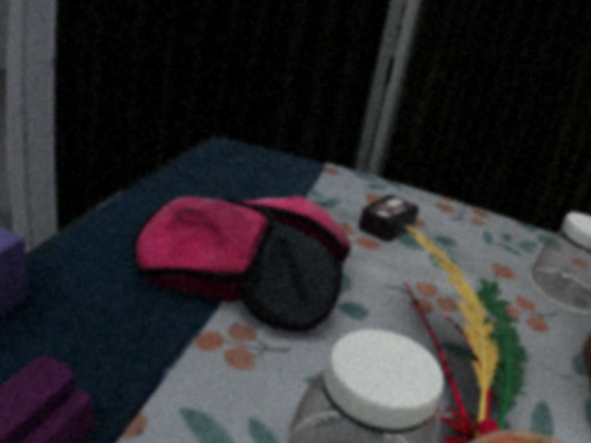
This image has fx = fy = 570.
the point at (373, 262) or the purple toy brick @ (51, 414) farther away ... The point at (373, 262)
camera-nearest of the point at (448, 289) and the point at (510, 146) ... The point at (448, 289)
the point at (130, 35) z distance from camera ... 65 centimeters
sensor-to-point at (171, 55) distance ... 68 centimeters
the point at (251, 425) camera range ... 29 centimeters
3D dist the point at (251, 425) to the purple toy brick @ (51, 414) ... 11 centimeters
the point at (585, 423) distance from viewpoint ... 33 centimeters
